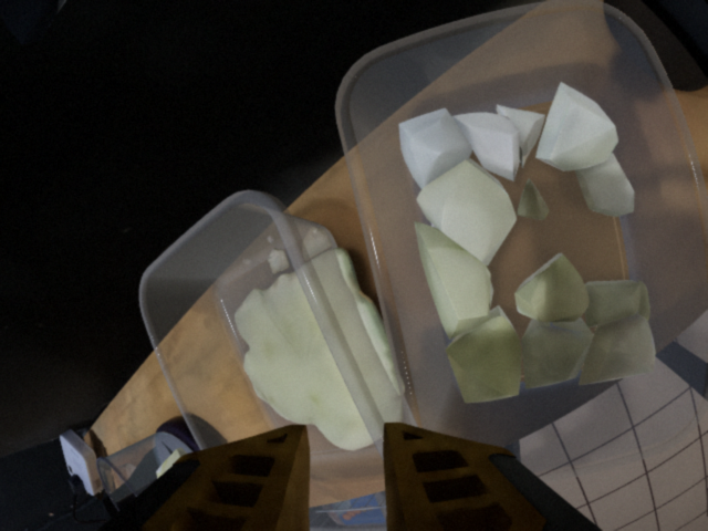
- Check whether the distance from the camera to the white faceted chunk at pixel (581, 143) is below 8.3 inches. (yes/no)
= yes
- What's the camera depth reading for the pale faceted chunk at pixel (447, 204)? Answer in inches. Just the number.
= 5.0
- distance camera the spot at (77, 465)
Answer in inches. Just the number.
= 13.6
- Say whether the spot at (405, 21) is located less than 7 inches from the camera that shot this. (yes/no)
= yes
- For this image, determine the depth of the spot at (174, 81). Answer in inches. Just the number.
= 3.5
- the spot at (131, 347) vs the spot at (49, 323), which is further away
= spot at (131, 347)
